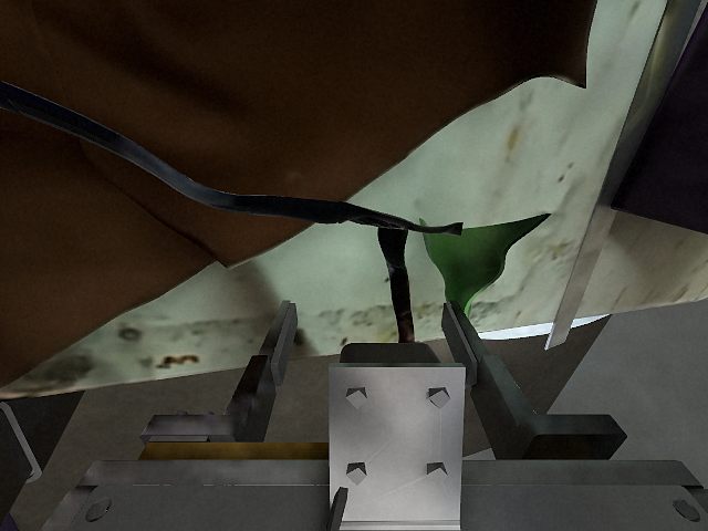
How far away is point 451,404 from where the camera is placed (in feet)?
0.189

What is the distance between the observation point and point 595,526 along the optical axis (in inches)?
2.43

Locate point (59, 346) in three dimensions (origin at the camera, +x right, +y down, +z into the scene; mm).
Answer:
(-150, 41, 147)

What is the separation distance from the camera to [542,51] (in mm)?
119

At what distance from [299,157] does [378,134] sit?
0.041 m

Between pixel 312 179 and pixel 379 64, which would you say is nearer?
pixel 379 64

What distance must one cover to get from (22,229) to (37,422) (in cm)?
42.5

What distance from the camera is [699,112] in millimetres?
215

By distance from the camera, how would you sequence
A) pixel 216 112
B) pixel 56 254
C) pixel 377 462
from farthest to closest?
1. pixel 56 254
2. pixel 216 112
3. pixel 377 462

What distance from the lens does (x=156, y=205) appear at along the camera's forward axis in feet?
0.418

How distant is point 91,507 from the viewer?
6.5 centimetres

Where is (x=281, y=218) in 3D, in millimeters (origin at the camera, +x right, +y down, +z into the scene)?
(-38, -25, 153)

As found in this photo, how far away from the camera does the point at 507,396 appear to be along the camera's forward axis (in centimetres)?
10.0

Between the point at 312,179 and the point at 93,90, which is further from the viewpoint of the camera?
the point at 312,179

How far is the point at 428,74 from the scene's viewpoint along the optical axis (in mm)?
135

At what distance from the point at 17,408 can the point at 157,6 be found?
49.2 cm

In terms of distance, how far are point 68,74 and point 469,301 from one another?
19.0cm
